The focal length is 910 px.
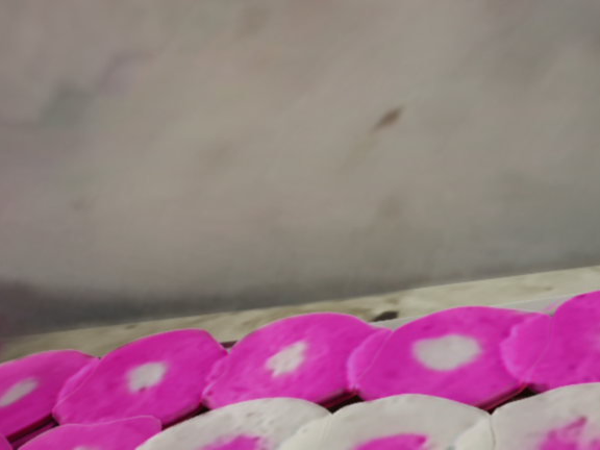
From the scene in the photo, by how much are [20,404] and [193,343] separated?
0.087 metres

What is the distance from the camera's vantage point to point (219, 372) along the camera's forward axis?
0.416 metres

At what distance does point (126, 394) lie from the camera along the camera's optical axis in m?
0.420

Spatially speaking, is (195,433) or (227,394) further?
(227,394)

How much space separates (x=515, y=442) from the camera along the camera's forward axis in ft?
0.958

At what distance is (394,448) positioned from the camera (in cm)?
31.0

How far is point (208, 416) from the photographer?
370 millimetres

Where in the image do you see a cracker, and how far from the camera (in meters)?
[318,341], 0.408 meters

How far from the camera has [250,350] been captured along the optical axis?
0.419m

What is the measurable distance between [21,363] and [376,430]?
0.240m

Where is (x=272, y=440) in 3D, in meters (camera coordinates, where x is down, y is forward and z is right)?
(0.080, 0.340, -0.010)

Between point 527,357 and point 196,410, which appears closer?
point 527,357

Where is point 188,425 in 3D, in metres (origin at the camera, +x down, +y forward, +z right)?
(0.080, 0.367, -0.045)

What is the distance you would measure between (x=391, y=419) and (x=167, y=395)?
0.125 metres

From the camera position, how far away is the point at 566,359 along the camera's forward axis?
1.108ft

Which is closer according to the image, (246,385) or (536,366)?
(536,366)

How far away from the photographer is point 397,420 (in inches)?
12.81

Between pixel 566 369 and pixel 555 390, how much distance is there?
0.021 meters
